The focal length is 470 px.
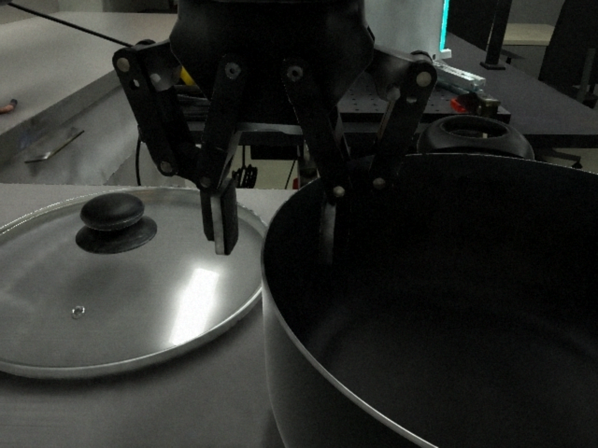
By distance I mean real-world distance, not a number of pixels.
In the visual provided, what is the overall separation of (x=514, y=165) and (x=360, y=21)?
18.6cm

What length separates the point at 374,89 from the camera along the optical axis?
693 mm

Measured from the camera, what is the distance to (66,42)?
51.65 inches

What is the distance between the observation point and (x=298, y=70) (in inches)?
7.12

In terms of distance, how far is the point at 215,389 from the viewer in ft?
0.91

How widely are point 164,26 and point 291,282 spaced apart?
5.206 feet

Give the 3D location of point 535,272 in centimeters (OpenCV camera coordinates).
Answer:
(17.0, 3.4, 33.7)

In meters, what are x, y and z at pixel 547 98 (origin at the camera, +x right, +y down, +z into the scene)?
(0.368, -0.187, 0.699)

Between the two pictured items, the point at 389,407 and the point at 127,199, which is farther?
the point at 127,199

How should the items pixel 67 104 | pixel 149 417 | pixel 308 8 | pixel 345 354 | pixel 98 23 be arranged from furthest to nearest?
pixel 98 23 → pixel 67 104 → pixel 345 354 → pixel 149 417 → pixel 308 8

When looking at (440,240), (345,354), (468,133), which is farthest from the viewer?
(468,133)

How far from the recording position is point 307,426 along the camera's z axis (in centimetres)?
17.3

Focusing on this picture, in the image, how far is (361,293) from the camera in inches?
13.43

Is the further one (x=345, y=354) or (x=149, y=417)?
(x=345, y=354)

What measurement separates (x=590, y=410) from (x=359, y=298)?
0.15 metres

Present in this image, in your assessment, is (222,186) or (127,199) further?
(127,199)

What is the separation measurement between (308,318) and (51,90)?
0.78m

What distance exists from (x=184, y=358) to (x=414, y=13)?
0.53m

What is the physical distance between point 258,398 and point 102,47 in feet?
4.09

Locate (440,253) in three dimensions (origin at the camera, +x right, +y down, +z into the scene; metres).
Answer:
(0.107, 0.022, 0.355)

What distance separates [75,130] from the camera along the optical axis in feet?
2.95

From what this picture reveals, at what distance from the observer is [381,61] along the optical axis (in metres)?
0.19

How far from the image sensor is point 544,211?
320 mm
